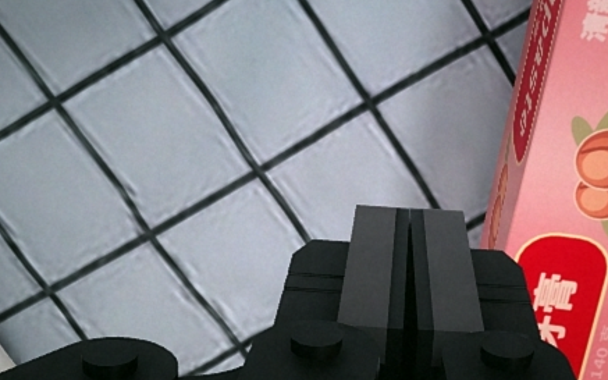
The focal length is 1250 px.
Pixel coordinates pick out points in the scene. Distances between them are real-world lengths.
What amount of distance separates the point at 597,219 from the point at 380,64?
3.04 inches

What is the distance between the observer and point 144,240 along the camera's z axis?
376 mm

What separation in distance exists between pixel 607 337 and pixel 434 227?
7.84 inches

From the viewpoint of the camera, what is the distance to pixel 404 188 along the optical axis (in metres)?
0.367

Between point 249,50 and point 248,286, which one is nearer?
point 249,50

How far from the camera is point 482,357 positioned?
0.376ft

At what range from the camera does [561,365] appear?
115mm

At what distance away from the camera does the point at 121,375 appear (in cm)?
11.0

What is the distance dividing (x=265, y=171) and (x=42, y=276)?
0.254ft

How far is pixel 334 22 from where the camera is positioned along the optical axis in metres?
0.348

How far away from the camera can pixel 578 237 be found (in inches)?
12.65

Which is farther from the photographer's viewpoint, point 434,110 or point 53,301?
point 53,301

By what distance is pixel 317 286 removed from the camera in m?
0.141

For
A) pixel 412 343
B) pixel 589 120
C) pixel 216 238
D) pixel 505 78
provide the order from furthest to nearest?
pixel 216 238 > pixel 505 78 > pixel 589 120 > pixel 412 343

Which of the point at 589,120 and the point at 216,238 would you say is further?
the point at 216,238

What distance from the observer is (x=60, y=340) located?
0.394m

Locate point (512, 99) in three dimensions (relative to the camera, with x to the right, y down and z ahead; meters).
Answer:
(0.059, -0.026, 0.351)

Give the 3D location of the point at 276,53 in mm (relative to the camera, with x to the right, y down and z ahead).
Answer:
(-8, -38, 353)

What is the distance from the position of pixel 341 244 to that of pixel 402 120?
0.210 meters

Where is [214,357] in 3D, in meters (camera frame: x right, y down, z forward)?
(-0.028, 0.052, 0.393)

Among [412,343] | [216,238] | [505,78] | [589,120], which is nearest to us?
[412,343]

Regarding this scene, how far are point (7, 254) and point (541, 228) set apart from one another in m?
0.164
